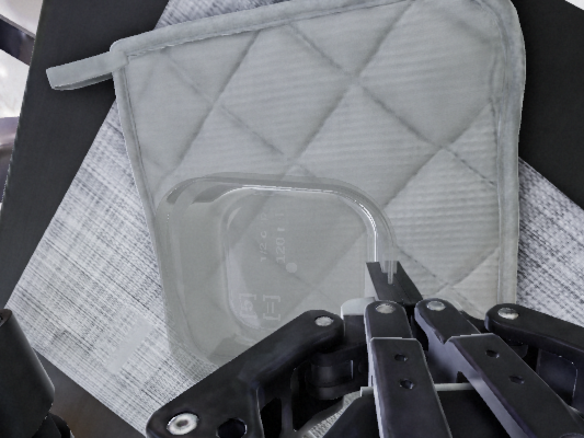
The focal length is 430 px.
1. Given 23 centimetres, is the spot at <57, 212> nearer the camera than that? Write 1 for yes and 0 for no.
0
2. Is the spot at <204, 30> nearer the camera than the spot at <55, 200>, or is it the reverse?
spot at <204, 30>
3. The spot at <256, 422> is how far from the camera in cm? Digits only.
8.3
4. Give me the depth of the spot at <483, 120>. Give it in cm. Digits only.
20.3
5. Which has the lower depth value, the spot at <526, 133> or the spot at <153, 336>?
spot at <526, 133>
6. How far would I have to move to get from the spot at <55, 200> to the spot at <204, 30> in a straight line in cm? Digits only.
16.0
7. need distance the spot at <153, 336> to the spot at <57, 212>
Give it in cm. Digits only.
10.8
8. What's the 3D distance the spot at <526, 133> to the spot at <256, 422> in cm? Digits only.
19.4
